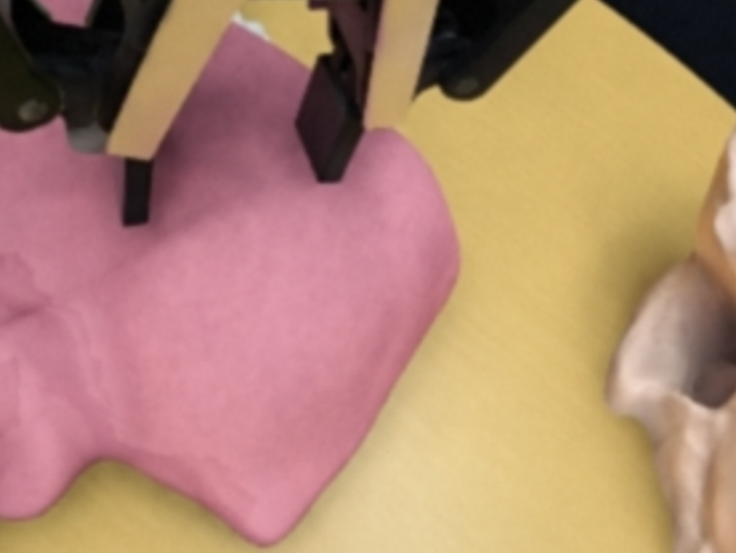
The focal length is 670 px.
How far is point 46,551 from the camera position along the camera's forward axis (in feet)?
0.526

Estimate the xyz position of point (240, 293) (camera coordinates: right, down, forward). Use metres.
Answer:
(-0.030, 0.004, 0.158)

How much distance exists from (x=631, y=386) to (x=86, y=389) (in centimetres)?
19.3

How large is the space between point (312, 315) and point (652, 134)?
28.2 centimetres

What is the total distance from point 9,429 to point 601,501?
19.9 cm

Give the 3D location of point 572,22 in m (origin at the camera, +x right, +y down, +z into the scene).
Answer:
(0.134, -0.163, 0.399)

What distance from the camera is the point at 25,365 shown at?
15.2cm

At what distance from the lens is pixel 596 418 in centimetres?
24.5

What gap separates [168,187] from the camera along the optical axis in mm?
171

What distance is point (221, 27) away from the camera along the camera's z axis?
102 mm

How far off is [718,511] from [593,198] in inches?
6.15

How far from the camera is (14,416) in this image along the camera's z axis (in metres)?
0.150

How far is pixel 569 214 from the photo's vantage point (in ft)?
0.978

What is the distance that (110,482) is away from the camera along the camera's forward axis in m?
0.177

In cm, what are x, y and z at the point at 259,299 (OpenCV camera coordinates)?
(-2.6, 0.5, 15.9)

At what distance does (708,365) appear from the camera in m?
0.268
